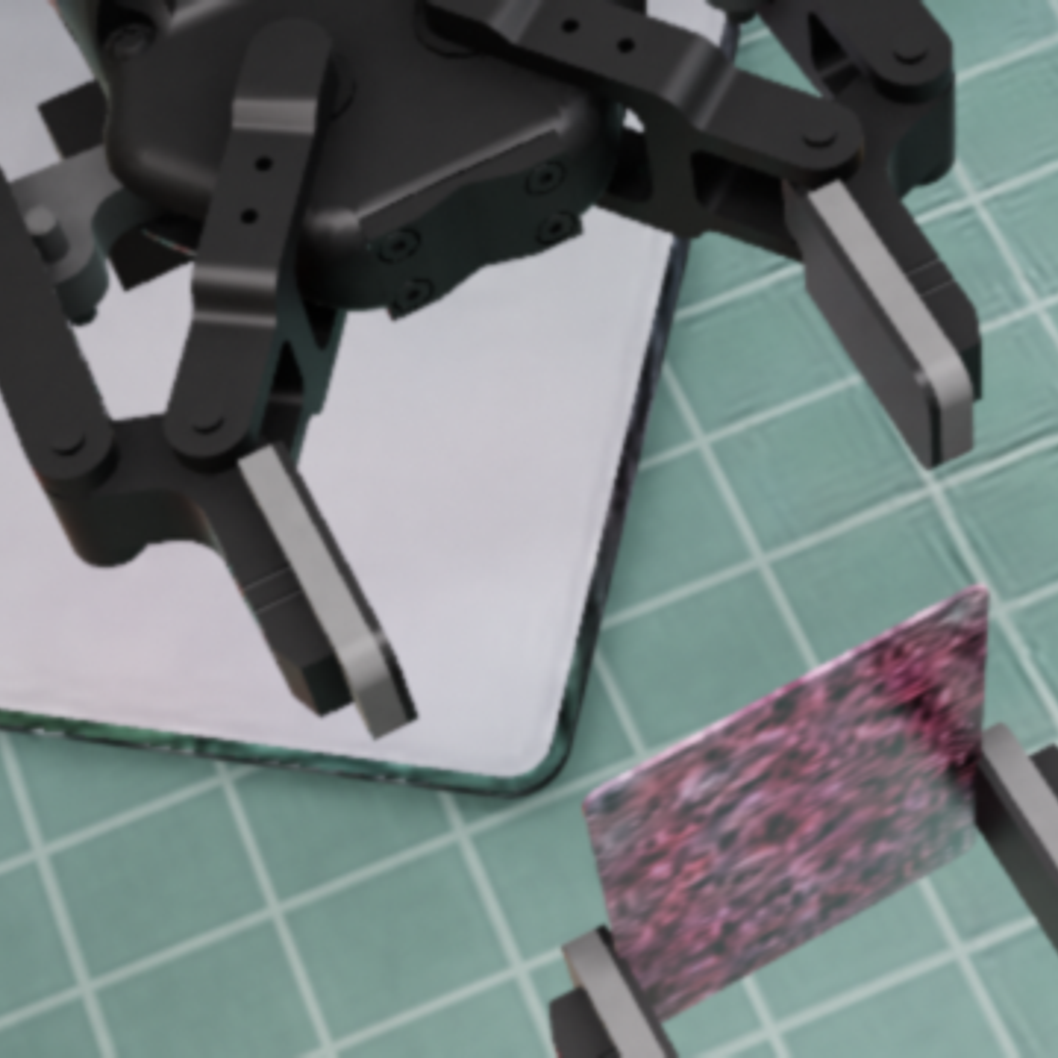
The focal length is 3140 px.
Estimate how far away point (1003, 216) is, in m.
0.829
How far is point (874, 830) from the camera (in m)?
0.433
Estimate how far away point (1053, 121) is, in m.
0.844
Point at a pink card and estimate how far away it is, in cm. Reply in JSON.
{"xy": [841, 824], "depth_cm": 42.5}
